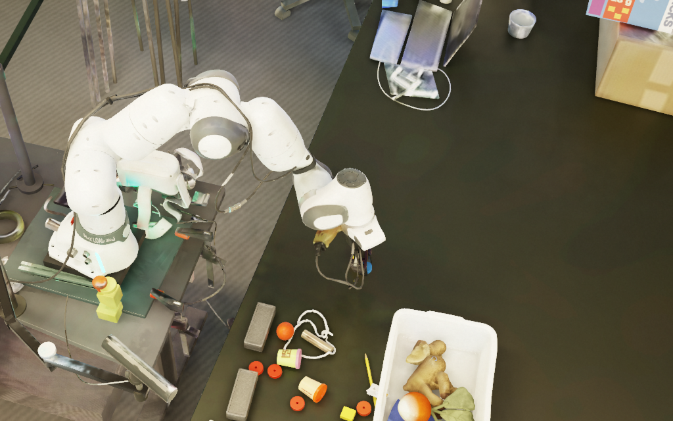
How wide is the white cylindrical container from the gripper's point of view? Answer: 0.3 ft
